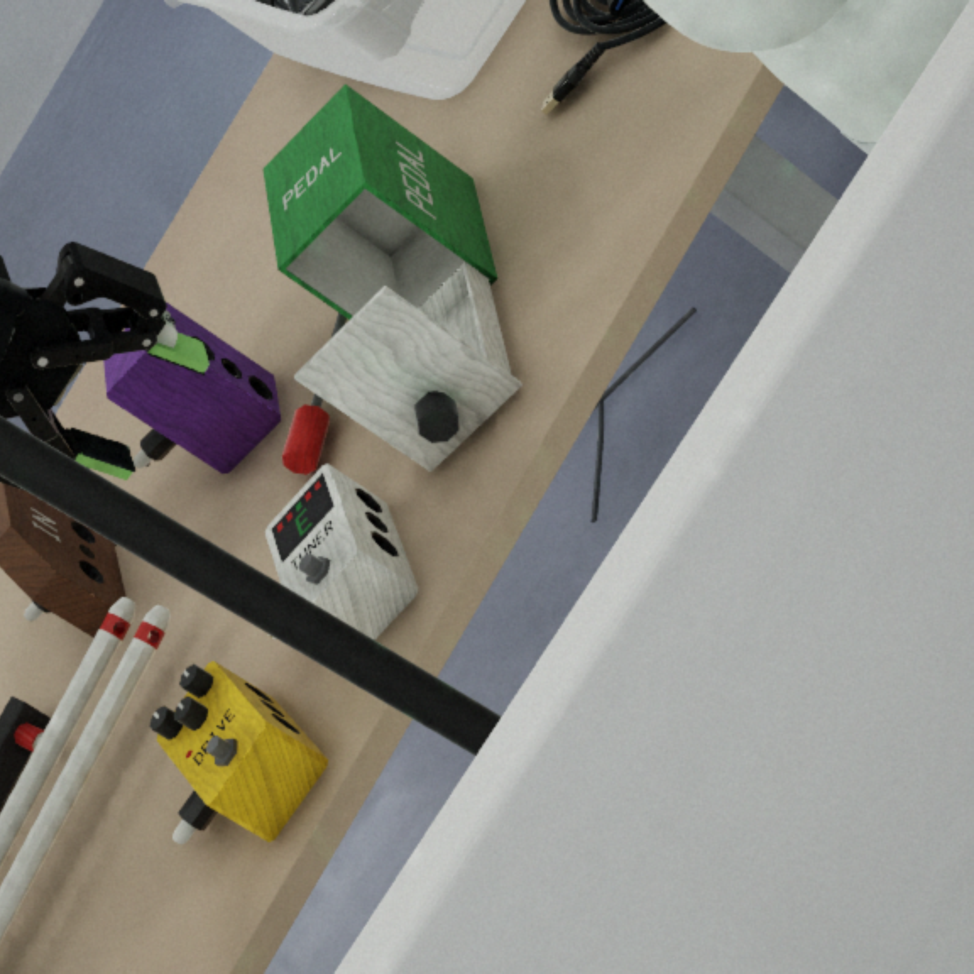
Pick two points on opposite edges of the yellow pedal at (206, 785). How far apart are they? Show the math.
Real size ≈ 9.3 cm
Opposite edges: (172, 834), (271, 696)
Apparent size = √((271 - 172)² + (834 - 696)²) = 170 px
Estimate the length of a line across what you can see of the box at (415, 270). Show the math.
Real size ≈ 10.4 cm
Opposite edges: (314, 294), (491, 254)
Apparent size = √((491 - 314)² + (294 - 254)²) = 181 px
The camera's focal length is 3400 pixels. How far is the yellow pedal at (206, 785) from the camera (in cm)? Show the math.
Distance from the camera = focal length · real size / apparent size = 3400 · 9.3 / 170 = 186.0 cm
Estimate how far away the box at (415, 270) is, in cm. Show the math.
Distance from the camera = focal length · real size / apparent size = 3400 · 10.4 / 181 = 195.4 cm
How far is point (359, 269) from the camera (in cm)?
197.8
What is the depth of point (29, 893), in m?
1.973
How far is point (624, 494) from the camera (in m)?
3.377
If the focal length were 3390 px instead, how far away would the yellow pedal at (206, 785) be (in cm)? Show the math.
Distance from the camera = focal length · real size / apparent size = 3390 · 9.3 / 170 = 185.5 cm
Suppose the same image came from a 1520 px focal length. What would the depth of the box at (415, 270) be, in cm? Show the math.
Distance from the camera = focal length · real size / apparent size = 1520 · 10.4 / 181 = 87.3 cm
